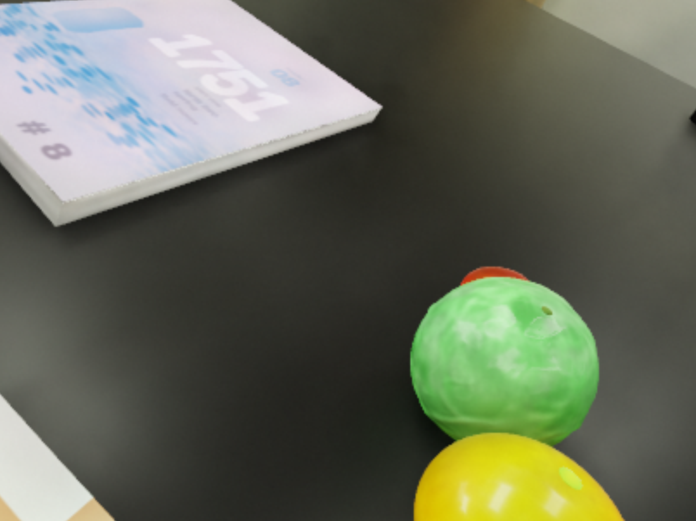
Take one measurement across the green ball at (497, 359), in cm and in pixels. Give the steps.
Physical span ≈ 7.5 cm
Endpoints: (410, 355), (599, 365)
Span in pixels = √((599 − 410)² + (365 − 355)²) = 189 px
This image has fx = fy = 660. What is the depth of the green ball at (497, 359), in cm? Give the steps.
Distance = focal length × physical span / span in pixels = 660 × 7.5 / 189 = 26.2 cm
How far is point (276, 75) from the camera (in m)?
0.508
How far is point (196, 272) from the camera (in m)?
0.338
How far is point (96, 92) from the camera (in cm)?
41.2
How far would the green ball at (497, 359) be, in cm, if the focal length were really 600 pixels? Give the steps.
Distance = focal length × physical span / span in pixels = 600 × 7.5 / 189 = 23.8 cm
